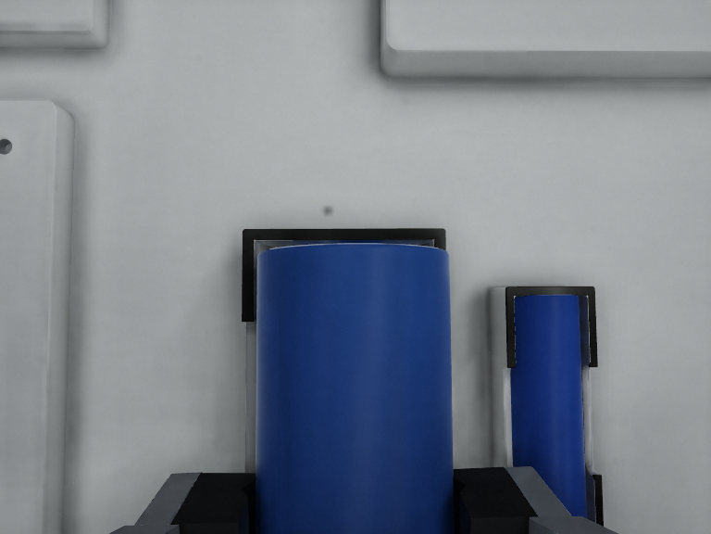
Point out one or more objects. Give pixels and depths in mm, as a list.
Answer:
- thick blue cylinder (357, 322): 69 mm

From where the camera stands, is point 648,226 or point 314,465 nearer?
point 314,465

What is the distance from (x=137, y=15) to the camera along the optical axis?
0.115 meters

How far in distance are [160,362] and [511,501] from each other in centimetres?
7.9

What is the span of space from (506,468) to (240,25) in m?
0.111

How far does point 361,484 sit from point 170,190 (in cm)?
7.9

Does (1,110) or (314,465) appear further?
(1,110)

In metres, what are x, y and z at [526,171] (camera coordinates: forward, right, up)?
(0.114, 0.040, 0.023)

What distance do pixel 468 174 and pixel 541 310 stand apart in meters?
0.036

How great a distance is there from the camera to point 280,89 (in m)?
0.114

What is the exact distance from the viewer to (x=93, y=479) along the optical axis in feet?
0.355

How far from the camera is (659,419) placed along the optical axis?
11.1 centimetres

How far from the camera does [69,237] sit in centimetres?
10.9

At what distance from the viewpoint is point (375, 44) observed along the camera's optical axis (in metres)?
0.115

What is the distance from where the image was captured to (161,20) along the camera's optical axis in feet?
0.377

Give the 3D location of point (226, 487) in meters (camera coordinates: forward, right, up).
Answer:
(0.077, -0.020, -0.035)

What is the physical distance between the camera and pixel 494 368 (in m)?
0.107
